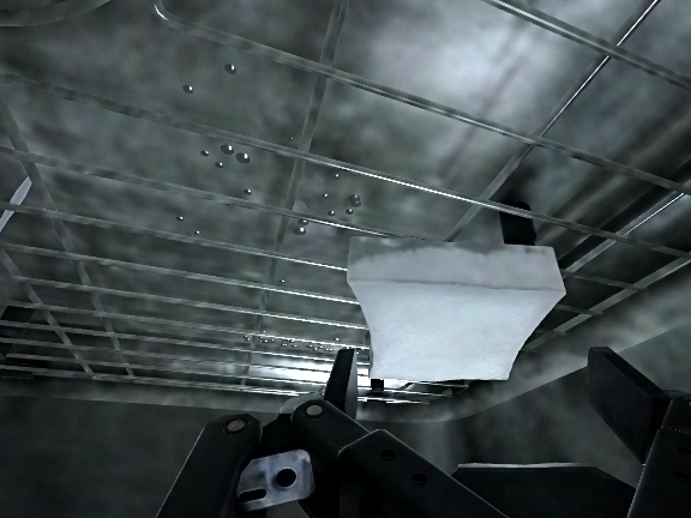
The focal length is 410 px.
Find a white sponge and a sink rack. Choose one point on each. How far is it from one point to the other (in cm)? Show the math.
White sponge: pixel (476, 329), depth: about 16.7 cm
Sink rack: pixel (10, 331), depth: about 24.3 cm
Offset across the image: about 26.4 cm
Depth offset = 24.3 - 16.7 = 7.6 cm
Distance = sqrt(offset across the image^2 + depth offset^2) = sqrt(26.4^2 + 7.6^2) = 27.5 cm
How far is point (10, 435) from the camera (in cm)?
26.7
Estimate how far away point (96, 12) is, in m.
0.114
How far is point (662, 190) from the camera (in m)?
0.171
